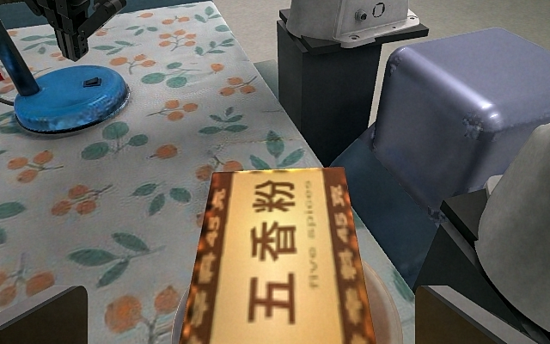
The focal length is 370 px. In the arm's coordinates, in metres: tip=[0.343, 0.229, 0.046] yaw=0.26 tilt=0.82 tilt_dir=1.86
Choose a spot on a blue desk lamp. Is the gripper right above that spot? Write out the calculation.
Blue desk lamp: at (73, 99)
Where the gripper would land: (254, 329)
Offset right in the image ≈ -0.241 m
Offset up in the image ≈ 0.337 m
Image right, in the arm's axes = (cos(yaw), sin(yaw)) = (cos(0.26), sin(0.26)) = (0.966, 0.257)
Image up, in the arm's axes = (-sin(yaw), cos(yaw)) = (-0.257, 0.966)
Move = offset right · image right + offset up · image up = -0.241 · (0.966, 0.257) + 0.337 · (-0.257, 0.966) = (-0.319, 0.264) m
Goal = tip + move = (0.343, 0.229) + (-0.319, 0.264) = (0.024, 0.493) m
Distance to move = √((-0.319)² + 0.264²) = 0.414 m
Lined up (within 0.02 m)? 0.414 ≥ 0.02, so no
